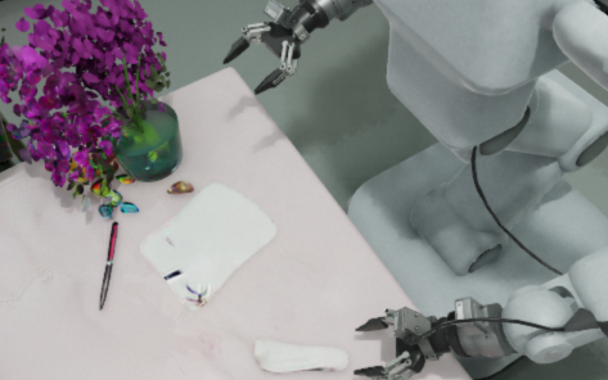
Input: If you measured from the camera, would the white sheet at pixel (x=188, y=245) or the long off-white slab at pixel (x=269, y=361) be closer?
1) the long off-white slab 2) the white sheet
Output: 1
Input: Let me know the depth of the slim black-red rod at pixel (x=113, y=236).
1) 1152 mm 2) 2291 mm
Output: 1
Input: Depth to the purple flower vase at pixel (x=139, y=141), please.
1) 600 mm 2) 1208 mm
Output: 2
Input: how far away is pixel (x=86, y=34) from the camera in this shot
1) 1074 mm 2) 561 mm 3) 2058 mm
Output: 1
